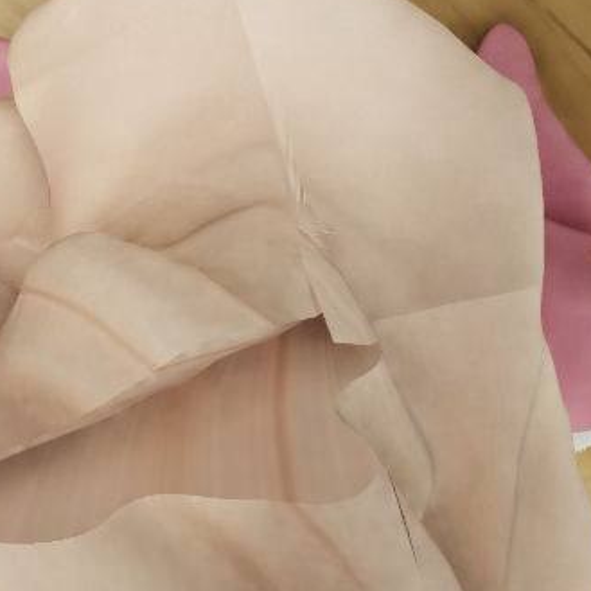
foreground pick, the peach cloth at column 171, row 478 vs the point at column 390, row 466 = peach cloth at column 171, row 478
foreground pick, the point at column 293, row 299 vs the point at column 178, row 69 = point at column 293, row 299
foreground pick, the point at column 270, row 273 vs the point at column 485, row 471 = point at column 270, row 273
foreground pick, the point at column 160, row 153 vs the point at column 401, row 466 = point at column 401, row 466
real distance the peach cloth at column 171, row 478 to the point at column 270, row 273 (m) = 0.031
dist the point at column 485, row 471 to the point at column 160, row 153 (m) = 0.078
